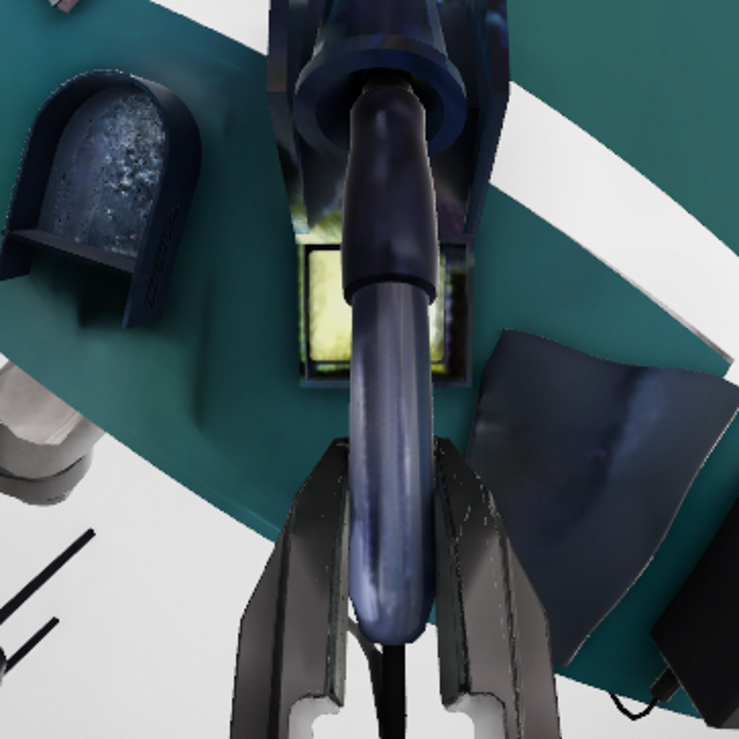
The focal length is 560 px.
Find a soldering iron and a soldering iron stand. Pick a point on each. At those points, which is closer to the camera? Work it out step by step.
Soldering iron: at (387, 267), depth ≈ 10.8 cm
Soldering iron stand: at (343, 21), depth ≈ 13.1 cm
Compare the depths: 10.8 < 13.1
Closer: soldering iron
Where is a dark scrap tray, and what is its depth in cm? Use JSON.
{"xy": [106, 127], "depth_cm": 23.4}
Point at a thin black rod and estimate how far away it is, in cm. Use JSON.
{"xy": [395, 715], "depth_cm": 7.9}
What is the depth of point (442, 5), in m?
0.193
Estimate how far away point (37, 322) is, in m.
0.253
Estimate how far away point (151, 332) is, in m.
0.254
